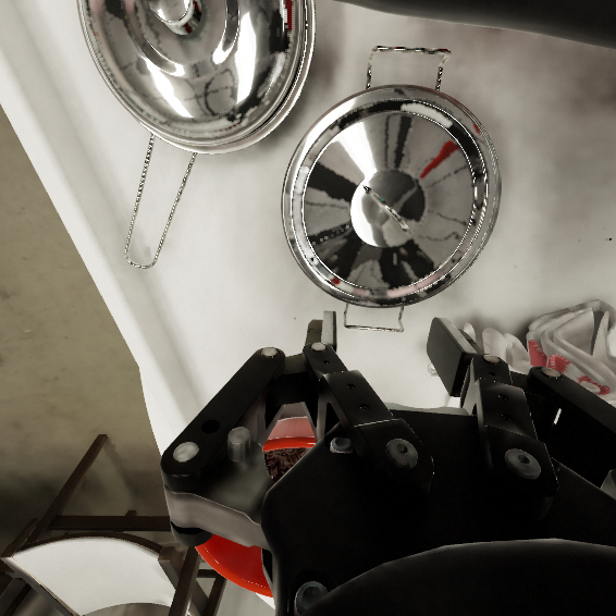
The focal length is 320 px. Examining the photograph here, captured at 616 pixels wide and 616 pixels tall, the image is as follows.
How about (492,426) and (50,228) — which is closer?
(492,426)

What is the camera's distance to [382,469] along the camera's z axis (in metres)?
0.07

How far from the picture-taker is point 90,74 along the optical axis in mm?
166

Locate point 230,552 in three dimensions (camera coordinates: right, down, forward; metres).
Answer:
(-0.058, 0.182, 0.242)

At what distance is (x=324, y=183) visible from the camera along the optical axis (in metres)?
0.15

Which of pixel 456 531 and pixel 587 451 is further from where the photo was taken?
pixel 587 451

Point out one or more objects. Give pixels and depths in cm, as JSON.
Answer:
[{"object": "armchair", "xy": [107, 573], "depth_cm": 97.0}, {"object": "steel lidded pot", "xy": [297, 78], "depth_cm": 14.1}]

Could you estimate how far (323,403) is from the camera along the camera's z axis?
0.330 ft

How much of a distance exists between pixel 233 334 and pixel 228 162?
10.8cm

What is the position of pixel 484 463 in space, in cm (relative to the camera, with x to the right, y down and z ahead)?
(4.1, 3.6, 7.5)

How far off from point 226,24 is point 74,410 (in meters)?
1.48

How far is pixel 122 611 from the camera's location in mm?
1290

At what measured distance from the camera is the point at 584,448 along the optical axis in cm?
9.7

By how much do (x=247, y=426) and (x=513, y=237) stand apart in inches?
7.16

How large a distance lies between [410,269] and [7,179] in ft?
3.99

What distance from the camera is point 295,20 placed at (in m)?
0.13

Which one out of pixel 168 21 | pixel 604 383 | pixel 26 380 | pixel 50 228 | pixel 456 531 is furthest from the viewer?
pixel 26 380

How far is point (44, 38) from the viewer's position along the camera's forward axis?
0.16 metres
